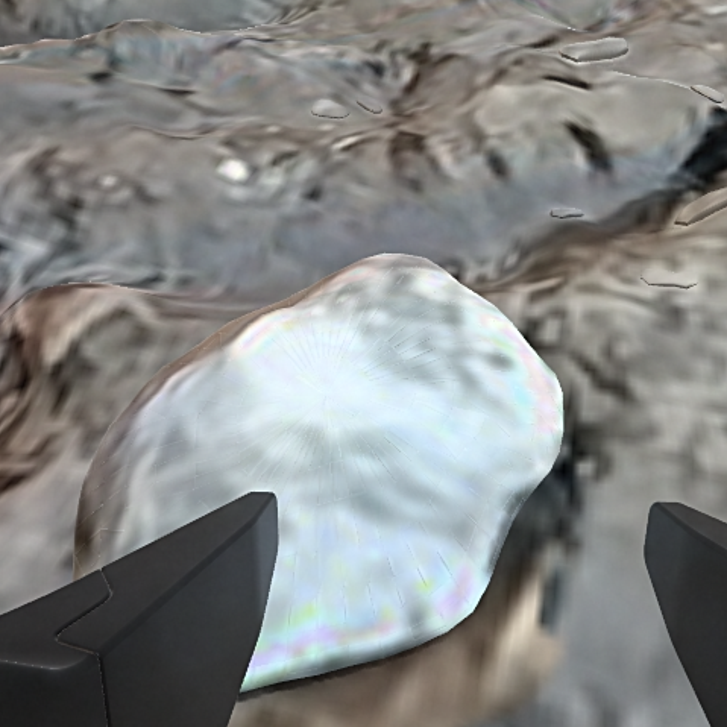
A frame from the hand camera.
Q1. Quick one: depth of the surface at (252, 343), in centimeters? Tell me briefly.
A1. The camera is separated from the surface at (252, 343) by 17.4 cm.

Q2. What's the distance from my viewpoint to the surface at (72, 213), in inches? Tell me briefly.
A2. The range from the camera to the surface at (72, 213) is 10.7 in.

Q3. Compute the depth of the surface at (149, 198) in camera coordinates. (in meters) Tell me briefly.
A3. From where the picture was taken, the surface at (149, 198) is about 0.271 m away.

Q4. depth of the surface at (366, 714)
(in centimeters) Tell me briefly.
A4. The surface at (366, 714) appears at a camera distance of 14.2 cm.

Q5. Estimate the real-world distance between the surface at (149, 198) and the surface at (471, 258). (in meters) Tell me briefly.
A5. The distance from the surface at (149, 198) to the surface at (471, 258) is 0.130 m.

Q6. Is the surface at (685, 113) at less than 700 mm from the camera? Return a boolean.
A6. true

